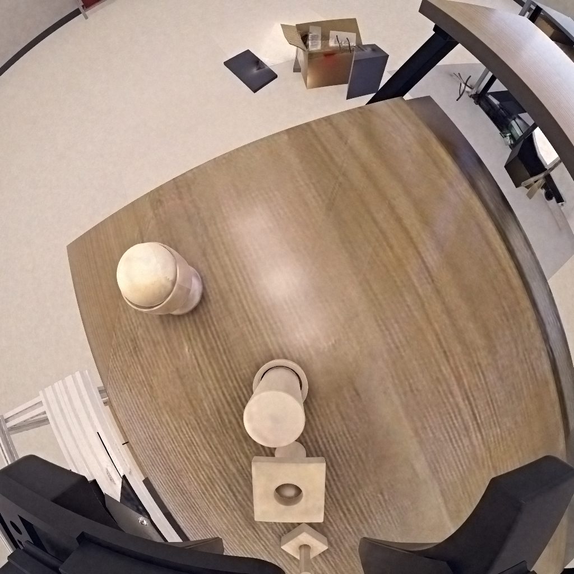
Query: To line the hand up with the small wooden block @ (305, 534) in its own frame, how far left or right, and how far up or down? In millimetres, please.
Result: right by 12 / down by 70
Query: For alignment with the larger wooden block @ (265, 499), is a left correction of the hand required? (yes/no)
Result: yes
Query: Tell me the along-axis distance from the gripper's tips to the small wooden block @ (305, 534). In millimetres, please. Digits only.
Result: 73
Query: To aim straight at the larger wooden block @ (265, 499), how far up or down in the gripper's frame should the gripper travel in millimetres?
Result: up by 7
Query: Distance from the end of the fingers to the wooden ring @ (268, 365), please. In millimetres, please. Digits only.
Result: 123
